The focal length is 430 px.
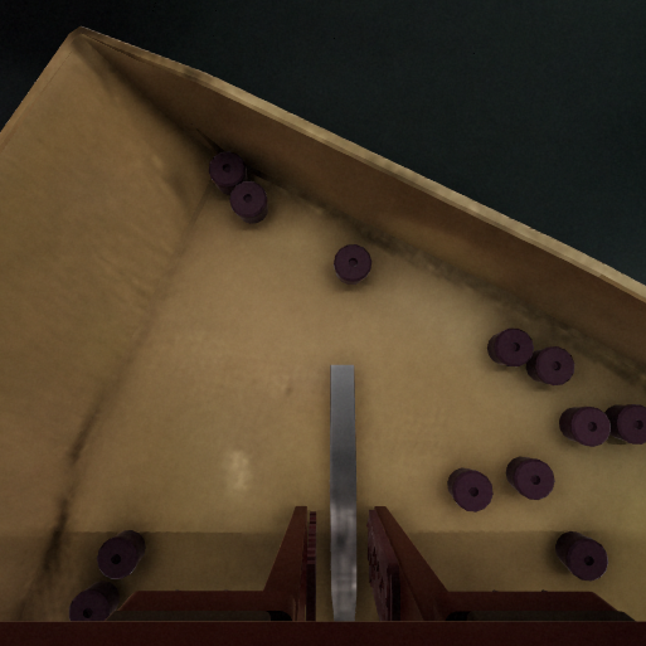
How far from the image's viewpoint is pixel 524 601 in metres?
0.065

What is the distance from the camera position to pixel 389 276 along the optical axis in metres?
0.159

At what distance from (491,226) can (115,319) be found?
0.405 feet

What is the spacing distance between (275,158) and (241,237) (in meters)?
0.031

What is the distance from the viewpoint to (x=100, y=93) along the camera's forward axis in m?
0.129

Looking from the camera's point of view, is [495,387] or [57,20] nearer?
[495,387]

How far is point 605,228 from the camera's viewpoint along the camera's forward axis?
0.164 m

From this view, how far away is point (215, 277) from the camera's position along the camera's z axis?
15.9cm

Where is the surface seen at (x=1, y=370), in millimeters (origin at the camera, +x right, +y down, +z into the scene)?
(-97, 14, 129)

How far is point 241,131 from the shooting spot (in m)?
0.139

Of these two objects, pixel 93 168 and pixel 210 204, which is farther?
pixel 210 204

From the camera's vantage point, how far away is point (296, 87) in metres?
0.171

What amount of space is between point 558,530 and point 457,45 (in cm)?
18.3

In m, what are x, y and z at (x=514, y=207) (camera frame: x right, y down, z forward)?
(0.072, -0.043, 0.165)

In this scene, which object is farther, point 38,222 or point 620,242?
point 620,242

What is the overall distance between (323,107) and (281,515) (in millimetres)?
152

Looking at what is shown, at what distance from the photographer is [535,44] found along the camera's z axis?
174 mm
